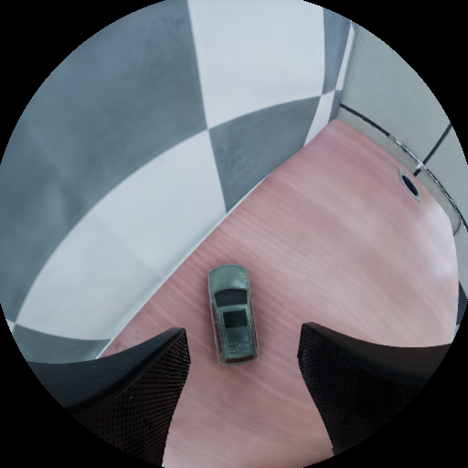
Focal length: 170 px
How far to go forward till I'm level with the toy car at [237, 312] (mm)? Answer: 25mm
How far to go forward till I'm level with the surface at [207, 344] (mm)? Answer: 35mm
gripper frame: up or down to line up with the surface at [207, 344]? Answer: down
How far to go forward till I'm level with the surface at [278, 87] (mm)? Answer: 20mm
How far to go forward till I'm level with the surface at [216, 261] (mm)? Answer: 60mm
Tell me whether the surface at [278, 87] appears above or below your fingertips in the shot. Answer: above
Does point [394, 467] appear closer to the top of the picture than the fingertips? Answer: nope
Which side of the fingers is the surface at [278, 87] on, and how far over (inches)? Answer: right by 1.1in
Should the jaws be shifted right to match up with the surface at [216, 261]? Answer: nope
